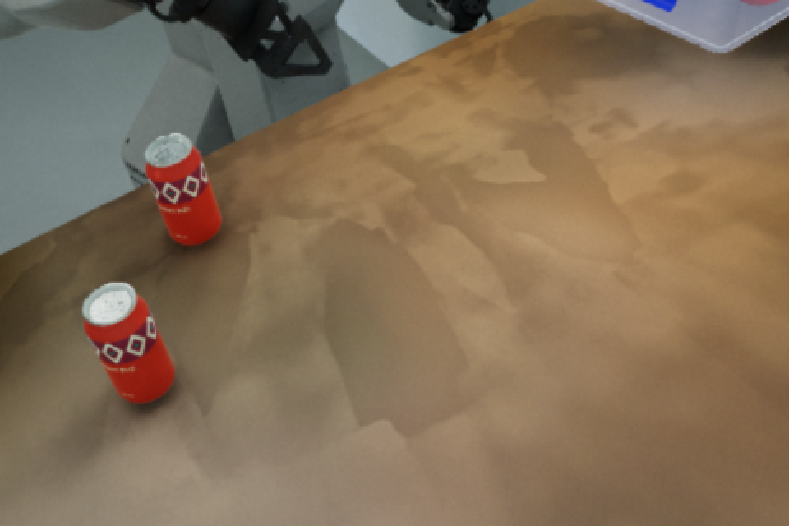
Along its longest axis, how long is the red can seen at (x=176, y=198)? -> 12.9 cm.
Judging by the image, how wide do you think the red can seen at (x=176, y=198) is? -> 6.3 cm.
What's the depth to the red can seen at (x=176, y=198)? -> 111.2 cm.
